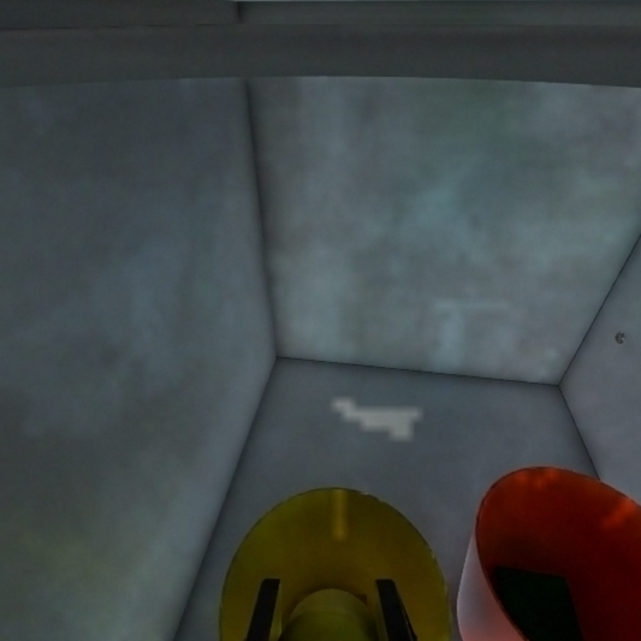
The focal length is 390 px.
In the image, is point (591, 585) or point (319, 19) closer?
point (591, 585)

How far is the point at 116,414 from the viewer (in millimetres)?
129

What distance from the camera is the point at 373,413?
29.2 centimetres

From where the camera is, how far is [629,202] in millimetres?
222

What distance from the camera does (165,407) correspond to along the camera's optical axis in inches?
6.30

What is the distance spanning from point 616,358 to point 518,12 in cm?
20.3

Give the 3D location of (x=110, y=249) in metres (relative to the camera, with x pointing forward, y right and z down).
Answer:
(0.119, -0.064, -0.022)

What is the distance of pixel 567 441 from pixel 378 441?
0.134 m

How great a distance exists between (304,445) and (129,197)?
19.9 cm

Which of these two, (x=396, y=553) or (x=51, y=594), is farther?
(x=396, y=553)

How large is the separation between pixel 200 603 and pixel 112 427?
0.130m

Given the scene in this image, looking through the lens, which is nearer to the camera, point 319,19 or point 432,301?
point 319,19

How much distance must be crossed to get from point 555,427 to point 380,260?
17.8 centimetres

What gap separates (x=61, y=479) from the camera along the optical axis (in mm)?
108

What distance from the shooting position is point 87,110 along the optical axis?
0.106 metres

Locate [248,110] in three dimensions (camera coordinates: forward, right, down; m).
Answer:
(0.225, -0.041, -0.121)

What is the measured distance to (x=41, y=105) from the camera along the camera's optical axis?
0.092 m

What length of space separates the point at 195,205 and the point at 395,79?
0.126 meters

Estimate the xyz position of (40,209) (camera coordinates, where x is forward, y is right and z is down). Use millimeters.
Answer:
(94, -67, -27)

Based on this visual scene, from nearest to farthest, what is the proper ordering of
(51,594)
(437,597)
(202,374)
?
(51,594) < (437,597) < (202,374)

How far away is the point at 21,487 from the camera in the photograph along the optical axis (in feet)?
0.311

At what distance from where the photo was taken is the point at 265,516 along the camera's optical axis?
0.486 ft

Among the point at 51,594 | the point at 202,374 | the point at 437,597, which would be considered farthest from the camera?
the point at 202,374
